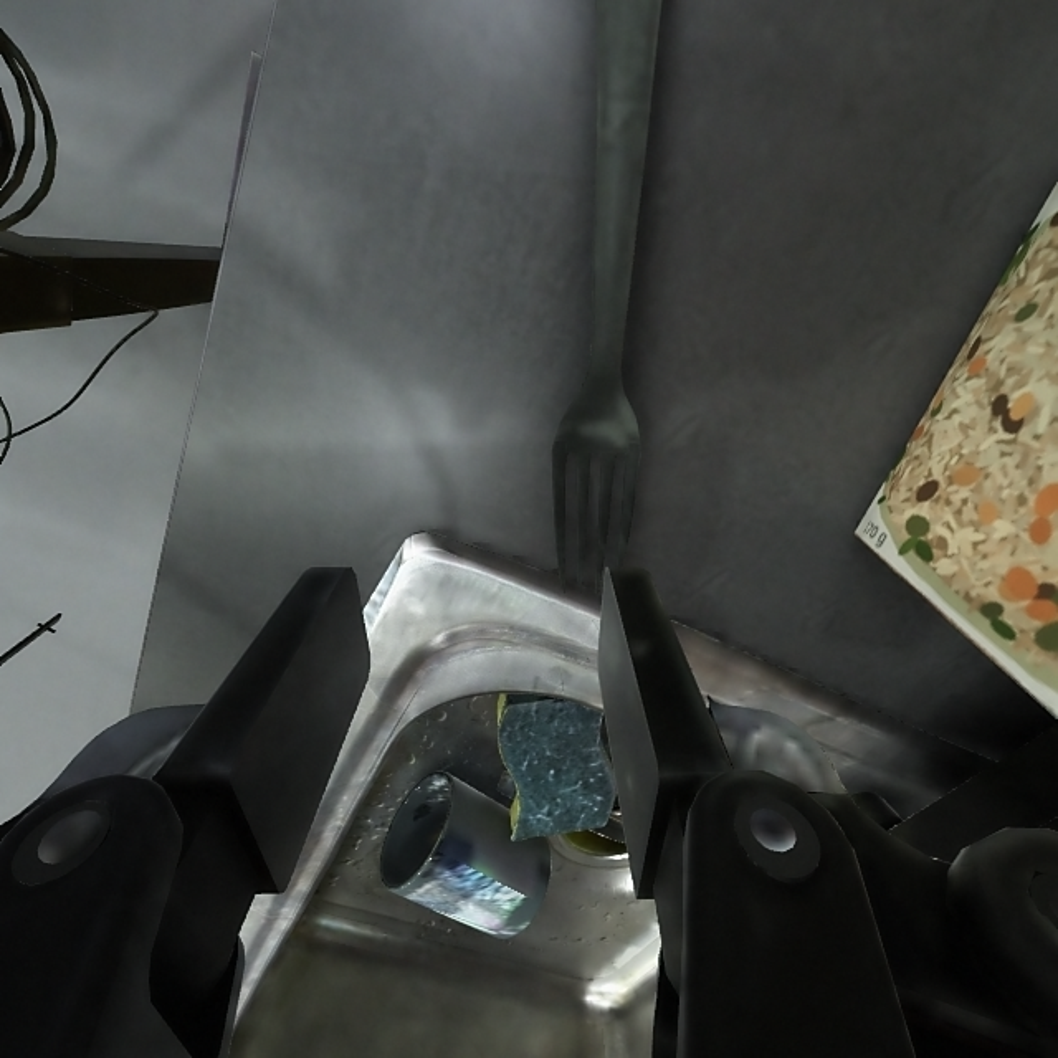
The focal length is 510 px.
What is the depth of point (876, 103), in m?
0.104
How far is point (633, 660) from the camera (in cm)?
6.0
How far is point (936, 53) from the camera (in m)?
0.101
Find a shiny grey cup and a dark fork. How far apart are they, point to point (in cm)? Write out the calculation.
Shiny grey cup: at (457, 845), depth ~ 32.3 cm
Dark fork: at (617, 166), depth ~ 10.2 cm
Offset in the image plane ~ 28.1 cm
Depth offset = 32.3 - 10.2 = 22.1 cm
Total distance = sqrt(offset in the image plane**2 + depth offset**2) = sqrt(28.1**2 + 22.1**2) = 35.7 cm
